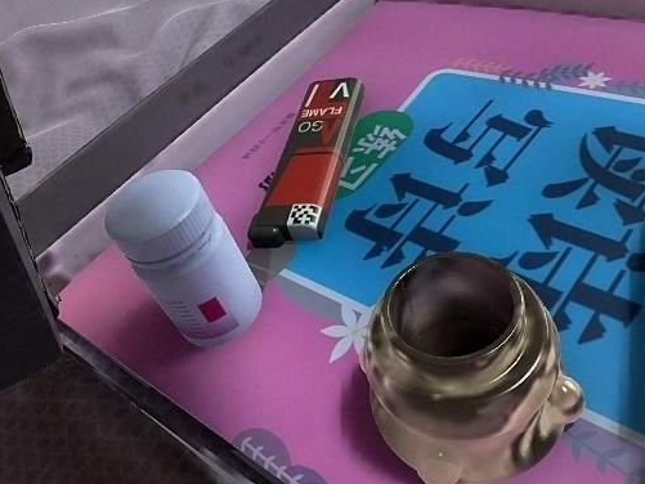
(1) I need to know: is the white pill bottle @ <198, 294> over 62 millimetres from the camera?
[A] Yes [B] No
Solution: [A]
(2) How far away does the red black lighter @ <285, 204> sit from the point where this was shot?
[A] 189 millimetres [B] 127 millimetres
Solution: [A]
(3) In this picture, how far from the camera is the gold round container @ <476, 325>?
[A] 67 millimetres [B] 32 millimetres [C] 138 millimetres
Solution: [C]
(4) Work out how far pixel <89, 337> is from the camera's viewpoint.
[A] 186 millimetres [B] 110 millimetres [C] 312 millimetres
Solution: [A]
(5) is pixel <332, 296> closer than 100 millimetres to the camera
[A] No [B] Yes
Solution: [A]
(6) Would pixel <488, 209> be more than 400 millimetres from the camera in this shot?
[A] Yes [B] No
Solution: [B]
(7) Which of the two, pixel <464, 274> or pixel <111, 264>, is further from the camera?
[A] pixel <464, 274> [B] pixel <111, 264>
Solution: [B]
